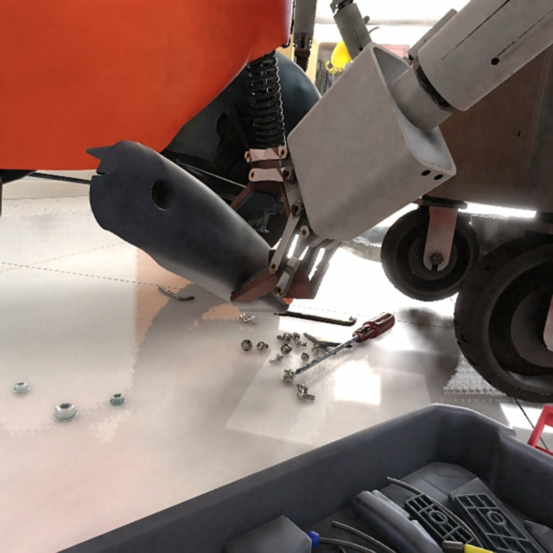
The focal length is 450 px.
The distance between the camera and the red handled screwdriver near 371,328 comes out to 61 cm.
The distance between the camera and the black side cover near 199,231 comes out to 29 cm.
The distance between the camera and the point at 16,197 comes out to 201 cm.
